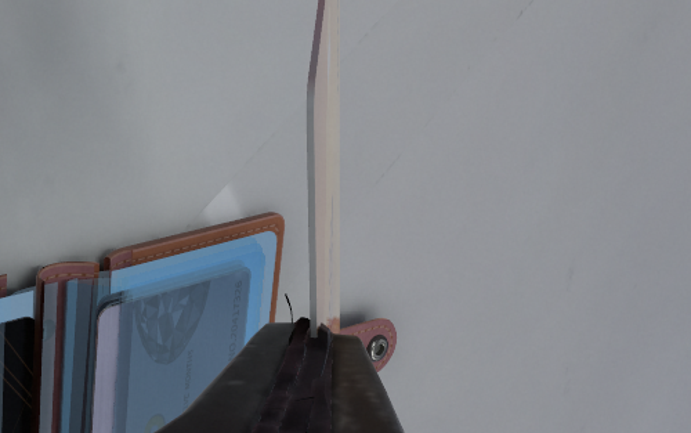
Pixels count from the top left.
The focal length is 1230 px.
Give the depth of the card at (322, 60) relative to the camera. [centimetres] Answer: about 13.3 centimetres
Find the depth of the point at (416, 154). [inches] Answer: about 16.3 inches
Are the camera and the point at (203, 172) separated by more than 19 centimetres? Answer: yes
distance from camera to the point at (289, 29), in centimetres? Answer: about 34.8 centimetres
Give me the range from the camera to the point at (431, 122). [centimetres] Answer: about 41.6 centimetres
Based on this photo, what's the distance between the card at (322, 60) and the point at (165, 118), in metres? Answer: about 0.192 metres
